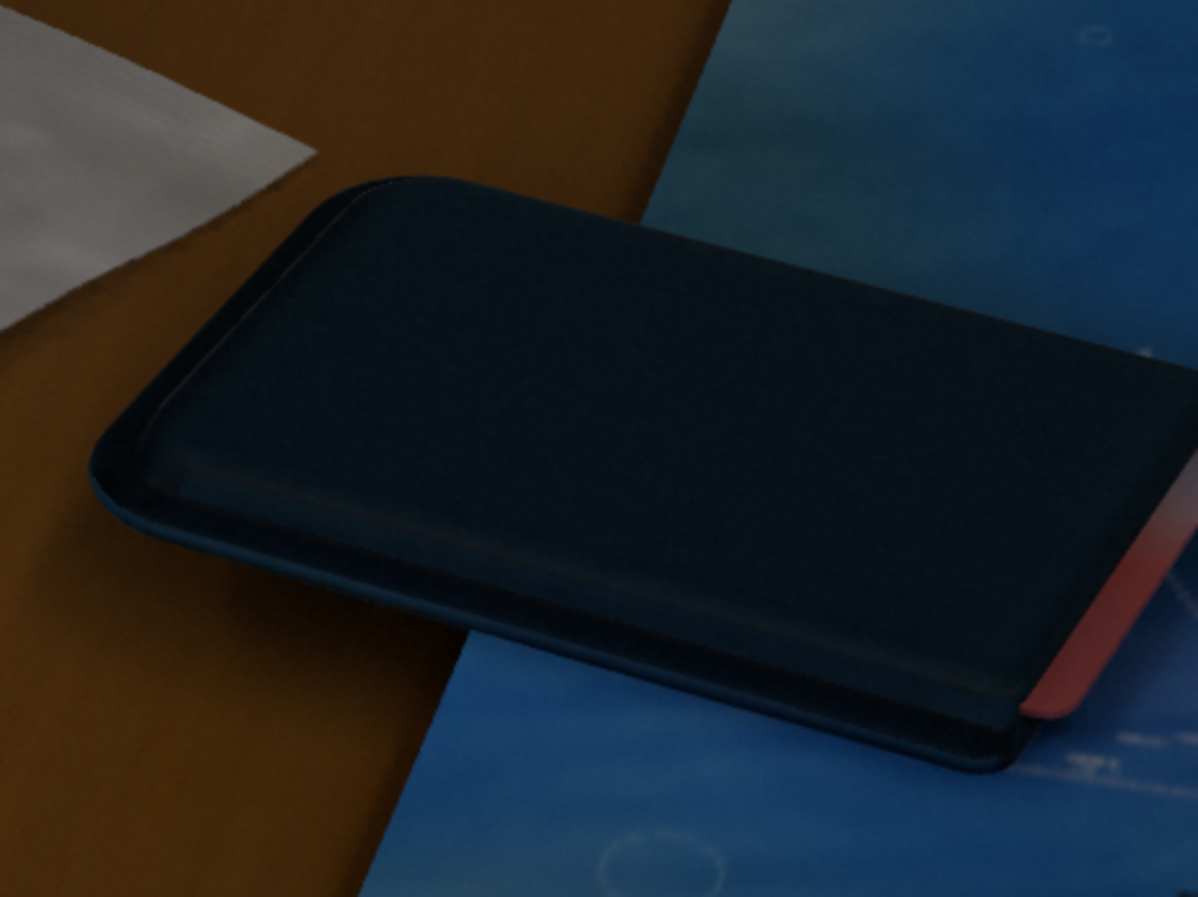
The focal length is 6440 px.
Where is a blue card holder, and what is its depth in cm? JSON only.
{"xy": [680, 488], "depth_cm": 55.8}
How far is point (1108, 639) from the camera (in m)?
0.543
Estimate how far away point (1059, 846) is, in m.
0.525
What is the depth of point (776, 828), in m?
0.526
